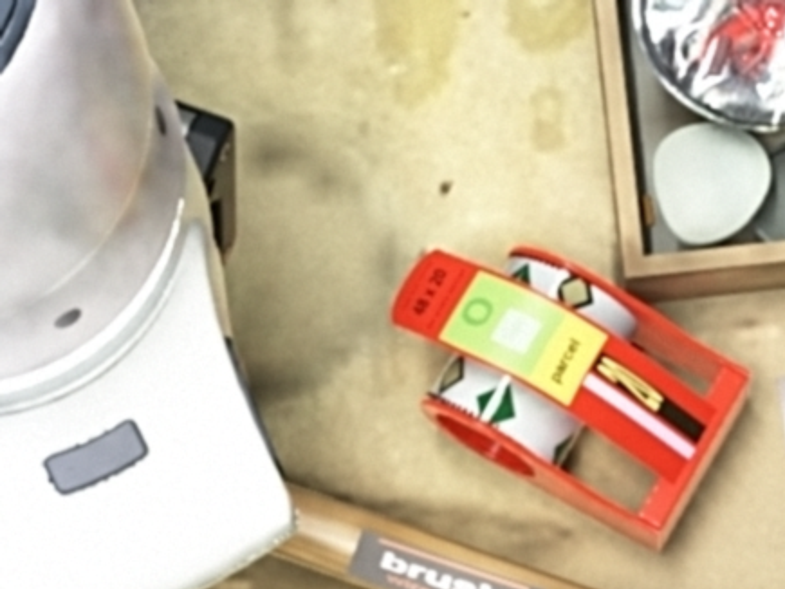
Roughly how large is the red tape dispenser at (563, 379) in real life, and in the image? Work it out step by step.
True span ≈ 10.2 cm
Opposite edges: (401, 287), (710, 464)
Span in the image = √((710 − 401)² + (464 − 287)²) = 356 px
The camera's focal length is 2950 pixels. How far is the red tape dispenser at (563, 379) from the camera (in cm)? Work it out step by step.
Depth = focal length × true span ÷ span in the image = 2950 × 10.2 ÷ 356 = 84.5 cm
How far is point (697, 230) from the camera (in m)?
0.864
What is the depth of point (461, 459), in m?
0.879
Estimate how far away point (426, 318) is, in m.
0.838
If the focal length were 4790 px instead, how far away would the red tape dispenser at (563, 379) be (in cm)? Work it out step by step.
Depth = focal length × true span ÷ span in the image = 4790 × 10.2 ÷ 356 = 137.2 cm
